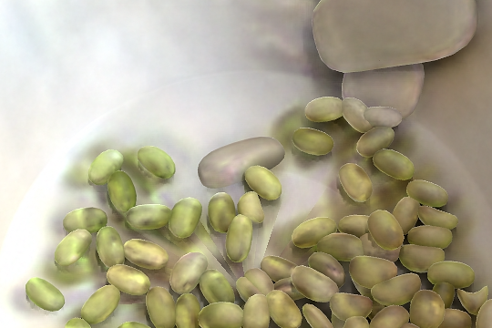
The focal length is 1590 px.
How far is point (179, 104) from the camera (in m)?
0.438
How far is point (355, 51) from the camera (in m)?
0.425
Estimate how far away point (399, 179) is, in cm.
42.2
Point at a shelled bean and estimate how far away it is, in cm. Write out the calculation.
Pixel: (185, 227)
Edge pixels: (178, 236), (191, 197)
Size in the image = √((191 − 178)² + (236 − 197)²) = 41 px
True size ≈ 1.1 cm
Distance = focal length × true size ÷ size in the image = 1590 × 1.1 ÷ 41 = 42.7 cm
